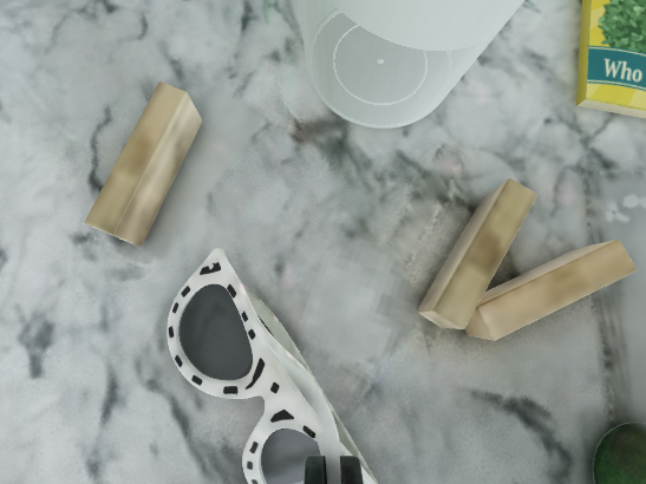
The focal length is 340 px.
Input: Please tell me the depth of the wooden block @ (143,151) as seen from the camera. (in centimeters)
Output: 16 cm
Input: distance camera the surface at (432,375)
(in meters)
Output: 0.17 m
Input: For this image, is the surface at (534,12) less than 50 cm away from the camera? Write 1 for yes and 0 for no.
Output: 1
